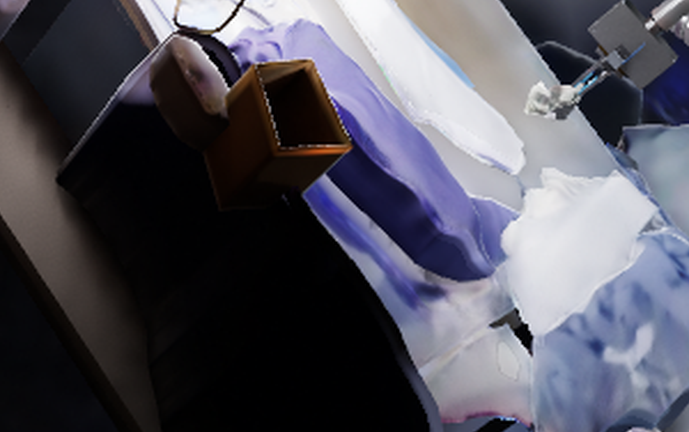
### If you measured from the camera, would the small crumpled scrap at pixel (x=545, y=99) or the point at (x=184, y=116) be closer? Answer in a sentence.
That's the point at (x=184, y=116).

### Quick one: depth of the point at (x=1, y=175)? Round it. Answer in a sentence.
I'd say 3.4 meters.

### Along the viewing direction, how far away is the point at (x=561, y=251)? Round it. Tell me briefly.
Roughly 3.4 meters from the viewpoint.

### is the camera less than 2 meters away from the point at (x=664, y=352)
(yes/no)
no

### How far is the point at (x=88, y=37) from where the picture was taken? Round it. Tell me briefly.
Approximately 3.5 meters.

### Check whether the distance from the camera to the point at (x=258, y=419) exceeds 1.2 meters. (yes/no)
yes

